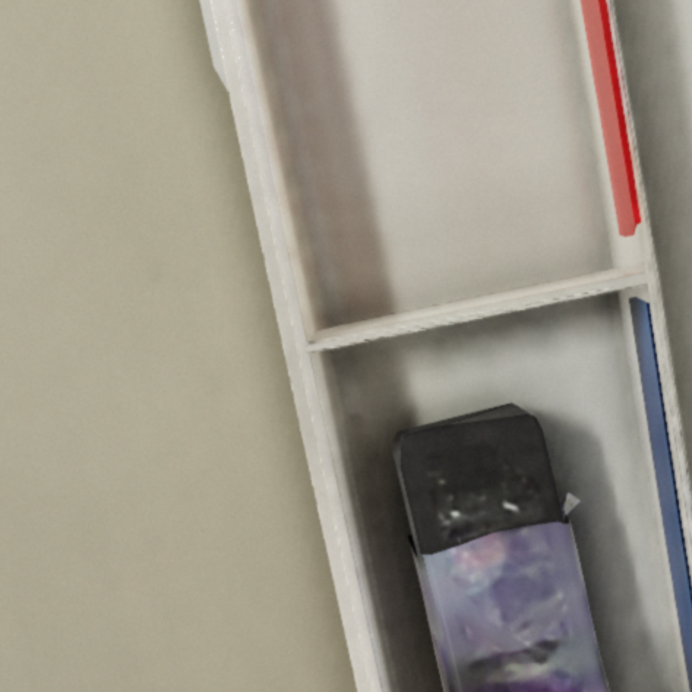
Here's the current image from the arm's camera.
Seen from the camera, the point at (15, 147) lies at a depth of 170 millimetres.
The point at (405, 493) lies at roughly 158 millimetres from the camera.
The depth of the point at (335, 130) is 168 millimetres.
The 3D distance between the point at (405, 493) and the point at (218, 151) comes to 45 millimetres.
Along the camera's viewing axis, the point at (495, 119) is 168 millimetres out.
